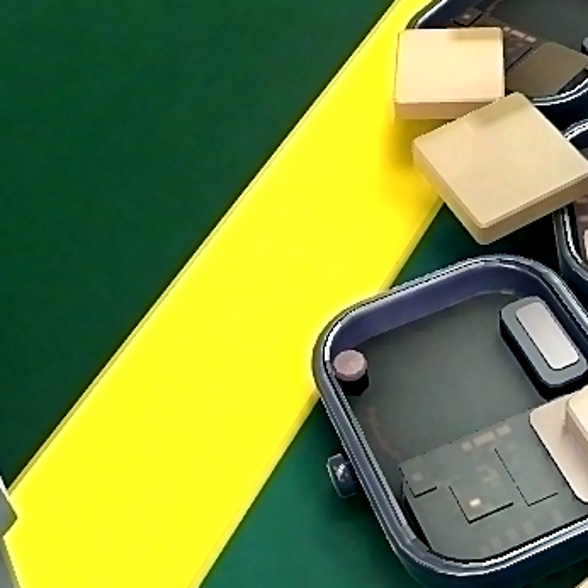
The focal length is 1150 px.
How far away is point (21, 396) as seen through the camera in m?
0.18

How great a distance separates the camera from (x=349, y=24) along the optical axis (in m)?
0.23

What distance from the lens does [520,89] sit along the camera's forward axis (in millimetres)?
189

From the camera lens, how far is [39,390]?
0.591 ft

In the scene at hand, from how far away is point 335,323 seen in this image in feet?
0.53

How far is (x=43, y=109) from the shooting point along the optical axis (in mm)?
225

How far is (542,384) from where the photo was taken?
0.505ft

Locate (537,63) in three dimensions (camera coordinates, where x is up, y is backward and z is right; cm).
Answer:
(3.9, -19.3, 4.2)

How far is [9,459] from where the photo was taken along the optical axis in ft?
0.57

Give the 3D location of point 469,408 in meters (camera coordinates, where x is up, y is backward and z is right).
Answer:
(-0.015, -0.157, 0.024)

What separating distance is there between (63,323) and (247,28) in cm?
7.9

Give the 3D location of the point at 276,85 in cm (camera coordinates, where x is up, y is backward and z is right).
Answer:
(4.0, -22.0, -0.3)

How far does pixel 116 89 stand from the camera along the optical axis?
22.6 centimetres
